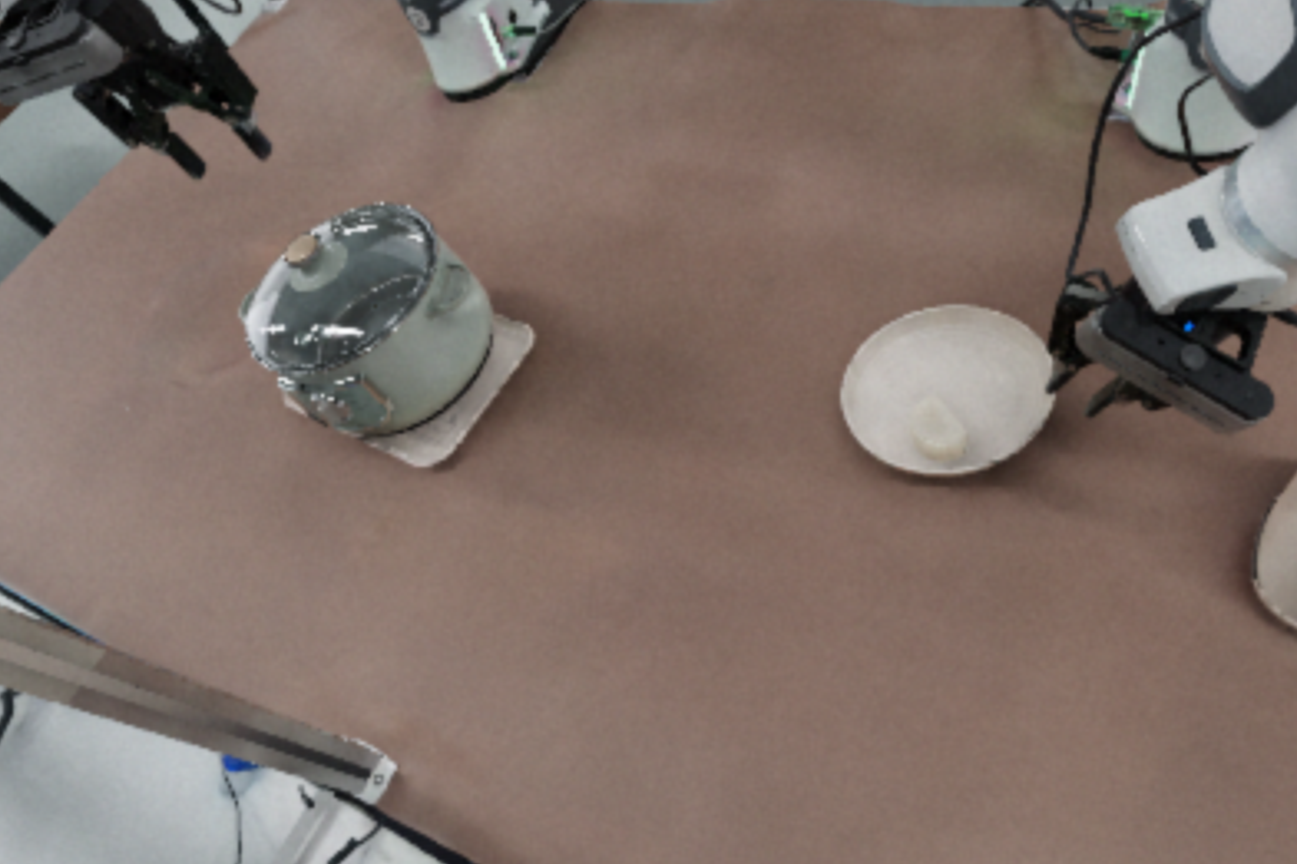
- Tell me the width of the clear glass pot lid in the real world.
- About 14 centimeters, judging by the image.
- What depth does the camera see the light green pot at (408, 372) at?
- 90 centimeters from the camera.
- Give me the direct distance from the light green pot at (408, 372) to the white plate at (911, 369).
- ~54 centimeters
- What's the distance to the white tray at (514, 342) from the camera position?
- It's roughly 101 centimeters from the lens.
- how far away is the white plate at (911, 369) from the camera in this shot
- Close to 84 centimeters.
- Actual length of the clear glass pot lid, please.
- around 22 centimeters
